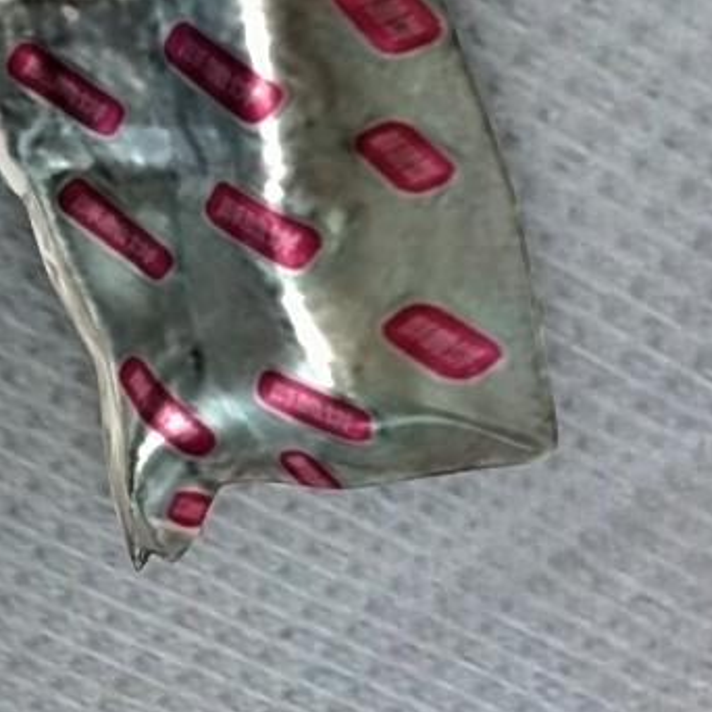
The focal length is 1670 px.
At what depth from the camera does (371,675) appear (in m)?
0.40

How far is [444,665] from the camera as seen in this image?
0.40m

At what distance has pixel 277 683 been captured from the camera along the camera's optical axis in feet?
1.31

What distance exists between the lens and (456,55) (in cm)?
29.7

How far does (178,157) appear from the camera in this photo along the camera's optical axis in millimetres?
296

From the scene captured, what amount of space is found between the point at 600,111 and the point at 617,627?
0.427ft

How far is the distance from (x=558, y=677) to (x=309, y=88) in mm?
175

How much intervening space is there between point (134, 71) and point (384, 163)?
0.05 meters

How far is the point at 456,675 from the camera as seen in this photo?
39.9cm

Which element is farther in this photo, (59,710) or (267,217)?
(59,710)

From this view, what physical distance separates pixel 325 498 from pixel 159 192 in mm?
99

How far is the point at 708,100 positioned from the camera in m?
0.32

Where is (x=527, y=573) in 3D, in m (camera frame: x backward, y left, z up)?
(-0.384, -0.039, -0.049)

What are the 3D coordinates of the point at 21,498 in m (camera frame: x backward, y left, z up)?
(-0.369, 0.073, -0.031)

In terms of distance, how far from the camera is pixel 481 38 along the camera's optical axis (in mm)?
315

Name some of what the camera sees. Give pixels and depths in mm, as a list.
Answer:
- silver snack packet (200,188): 296 mm
